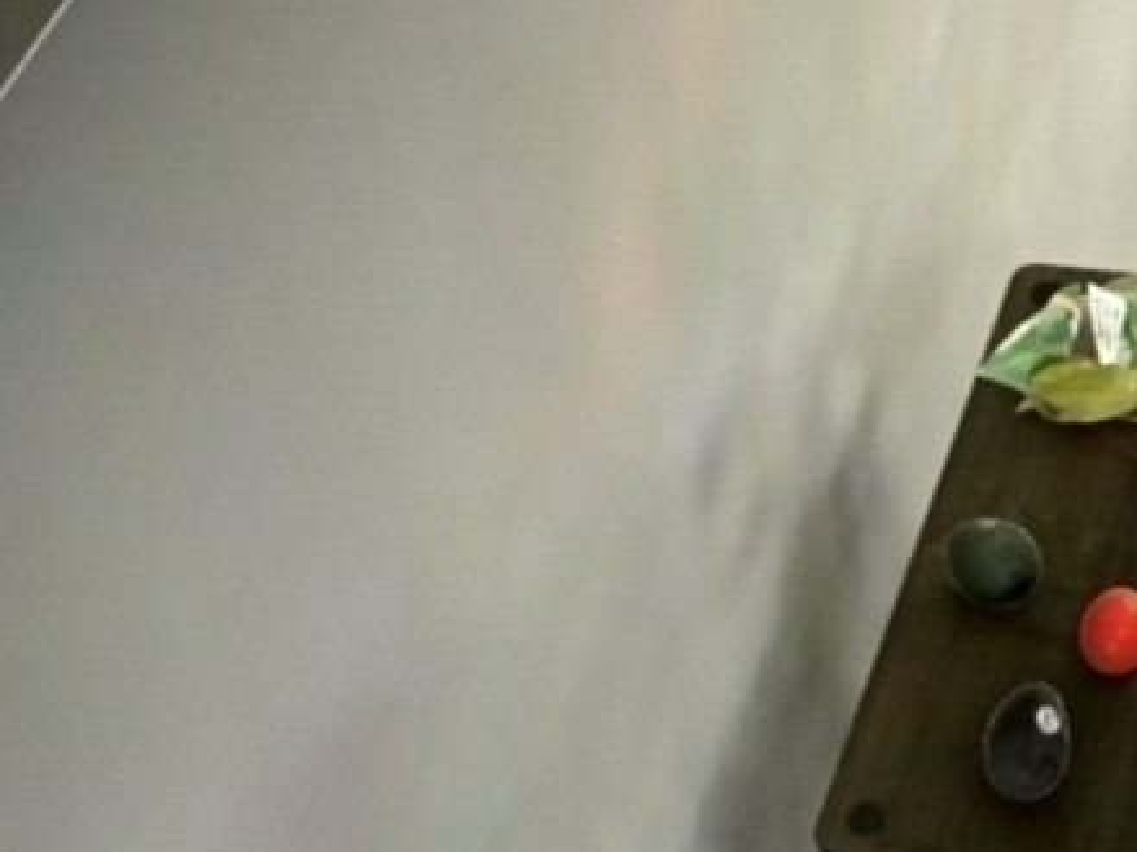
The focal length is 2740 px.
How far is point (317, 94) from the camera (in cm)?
138.3
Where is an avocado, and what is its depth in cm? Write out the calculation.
Location: (993, 560)
Endpoints: (945, 563), (1040, 563)
Apparent size = 1040 - 945 = 95 px
Real size ≈ 6.8 cm
Depth = focal length * real size / apparent size = 2740 * 6.8 / 95 = 196.1 cm
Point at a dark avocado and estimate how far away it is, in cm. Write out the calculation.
Location: (1039, 739)
Endpoints: (1026, 684), (1026, 802)
Apparent size = 802 - 684 = 118 px
Real size ≈ 8.5 cm
Depth = focal length * real size / apparent size = 2740 * 8.5 / 118 = 197.4 cm
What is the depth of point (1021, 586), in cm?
198.2
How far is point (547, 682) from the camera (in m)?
1.75
